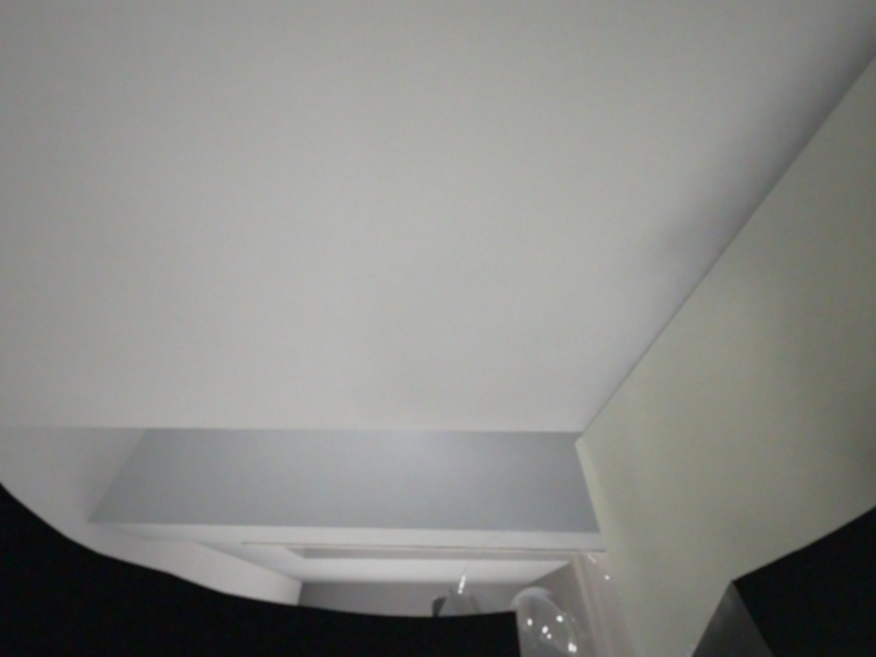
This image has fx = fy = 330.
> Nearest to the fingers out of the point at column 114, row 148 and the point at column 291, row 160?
the point at column 291, row 160
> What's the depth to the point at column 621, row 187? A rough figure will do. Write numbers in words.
thirty-three centimetres
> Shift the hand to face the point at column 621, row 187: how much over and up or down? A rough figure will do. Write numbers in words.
right: seventeen centimetres and up: sixteen centimetres
